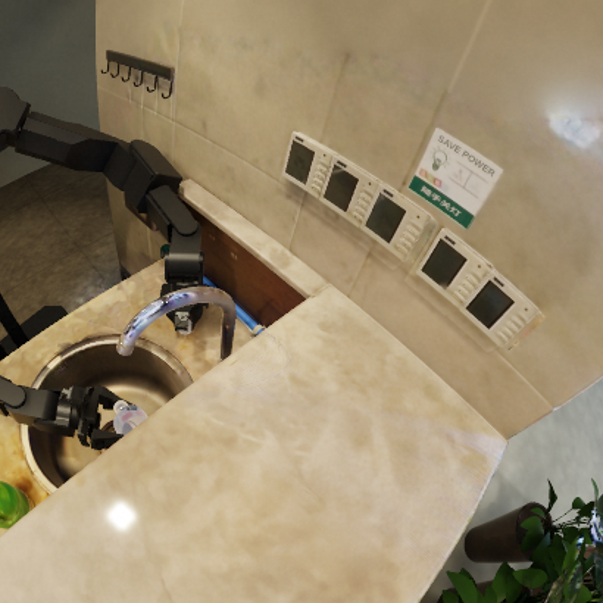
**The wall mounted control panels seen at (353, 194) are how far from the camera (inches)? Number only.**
21.4

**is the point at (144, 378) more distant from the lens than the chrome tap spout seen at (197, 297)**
Yes.

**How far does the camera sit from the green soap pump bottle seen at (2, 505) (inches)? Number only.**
15.3

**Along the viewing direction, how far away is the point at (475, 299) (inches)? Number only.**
19.1

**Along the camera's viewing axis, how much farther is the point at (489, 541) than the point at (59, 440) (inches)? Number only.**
19.1

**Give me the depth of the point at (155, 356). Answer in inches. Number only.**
30.0

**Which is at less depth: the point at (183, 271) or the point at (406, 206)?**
point at (406, 206)

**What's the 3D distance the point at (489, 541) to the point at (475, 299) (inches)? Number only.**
52.5

